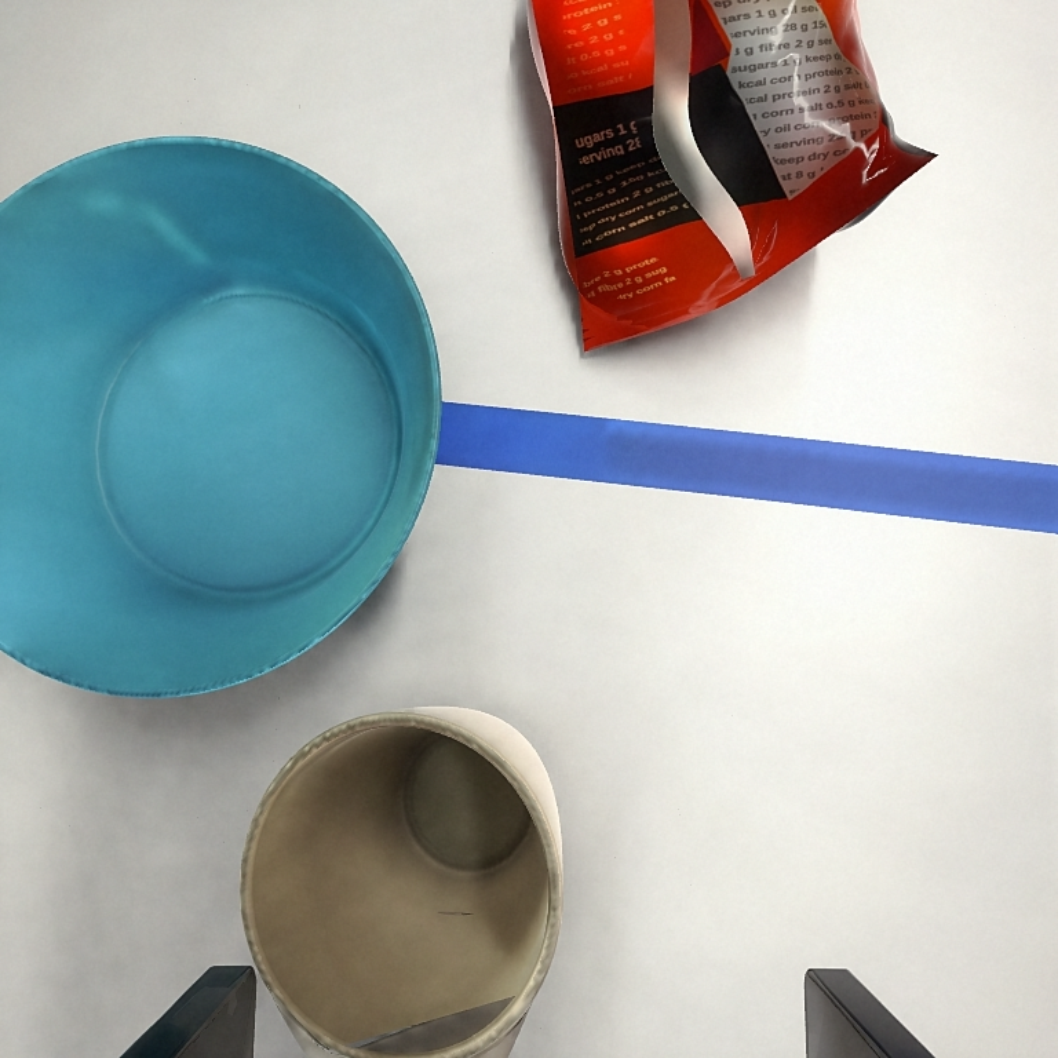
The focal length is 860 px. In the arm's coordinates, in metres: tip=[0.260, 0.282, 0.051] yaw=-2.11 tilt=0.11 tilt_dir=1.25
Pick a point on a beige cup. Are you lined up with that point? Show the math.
Beige cup: pixel (404, 841)
Spot straight below the gripper: (552, 892)
Error right in the picture ≈ -0.060 m
Error up in the picture ≈ -0.015 m (measured parallel to the ground, though from here the point appears above the landing spot)
Picture right, in the arm's axes = (cos(yaw), sin(yaw)) = (cos(-2.11), sin(-2.11)) = (-0.513, -0.858)
Picture up, in the arm's axes = (-sin(yaw), cos(yaw)) = (0.858, -0.513)
Move = error right × picture right + error up × picture up = -0.060 × (-0.513, -0.858) + (-0.015) × (0.858, -0.513) = (0.018, 0.059) m
Target = tip + move = (0.260, 0.282) + (0.018, 0.059) = (0.278, 0.341) m
Distance to move = √(0.018² + 0.059²) = 0.062 m
Lined up (within 0.02 m)? 0.062 ≥ 0.02, so no
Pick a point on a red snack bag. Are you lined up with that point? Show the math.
Red snack bag: pixel (734, 171)
Spot straight below the gripper: (552, 892)
Error right in the picture ≈ 0.052 m
Error up in the picture ≈ 0.199 m
Picture right, in the arm's axes = (cos(yaw), sin(yaw)) = (cos(-2.11), sin(-2.11)) = (-0.513, -0.858)
Picture up, in the arm's axes = (-sin(yaw), cos(yaw)) = (0.858, -0.513)
Move = error right × picture right + error up × picture up = 0.052 × (-0.513, -0.858) + 0.199 × (0.858, -0.513) = (0.144, -0.147) m
Target = tip + move = (0.260, 0.282) + (0.144, -0.147) = (0.404, 0.135) m
Distance to move = √(0.144² + (-0.147)²) = 0.206 m
Lined up (within 0.02 m)? 0.206 ≥ 0.02, so no
